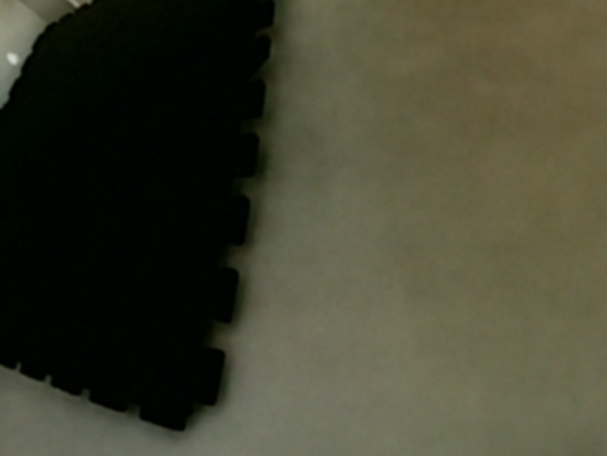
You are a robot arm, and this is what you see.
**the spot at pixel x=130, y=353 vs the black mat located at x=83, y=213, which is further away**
the black mat located at x=83, y=213

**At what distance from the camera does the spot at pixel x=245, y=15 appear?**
444 mm

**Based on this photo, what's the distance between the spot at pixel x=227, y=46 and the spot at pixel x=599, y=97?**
337 mm

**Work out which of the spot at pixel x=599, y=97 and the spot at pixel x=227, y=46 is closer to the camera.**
the spot at pixel x=599, y=97

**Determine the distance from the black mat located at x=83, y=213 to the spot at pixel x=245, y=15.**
267 mm

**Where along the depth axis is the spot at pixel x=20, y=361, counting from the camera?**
386 mm

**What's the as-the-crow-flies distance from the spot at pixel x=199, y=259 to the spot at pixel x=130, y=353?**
91 mm

